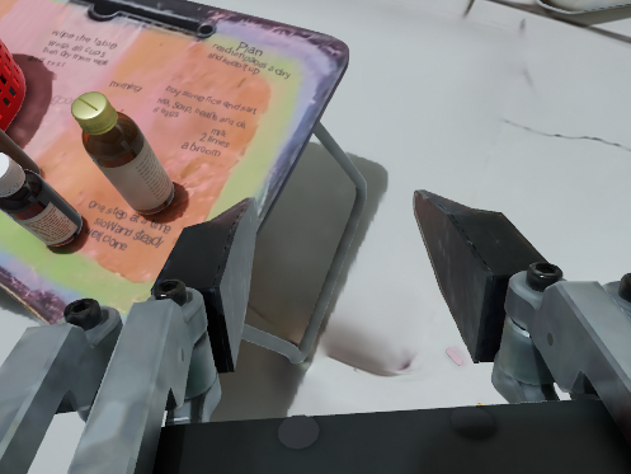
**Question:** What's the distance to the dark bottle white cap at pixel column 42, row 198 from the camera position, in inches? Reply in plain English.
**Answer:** That's 15.8 in.

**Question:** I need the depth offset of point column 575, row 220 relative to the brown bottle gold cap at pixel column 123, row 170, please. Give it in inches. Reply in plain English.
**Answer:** Point column 575, row 220 sits 13.8 in further back.

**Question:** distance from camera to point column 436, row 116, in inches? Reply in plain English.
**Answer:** 33.8 in from the camera.

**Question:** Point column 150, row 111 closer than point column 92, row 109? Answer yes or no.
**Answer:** no

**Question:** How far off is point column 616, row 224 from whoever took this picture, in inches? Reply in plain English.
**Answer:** Roughly 29.2 in from the viewpoint.

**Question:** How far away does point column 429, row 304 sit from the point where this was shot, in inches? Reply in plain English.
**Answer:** Close to 27.1 in.

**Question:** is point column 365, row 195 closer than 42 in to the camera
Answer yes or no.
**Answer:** yes

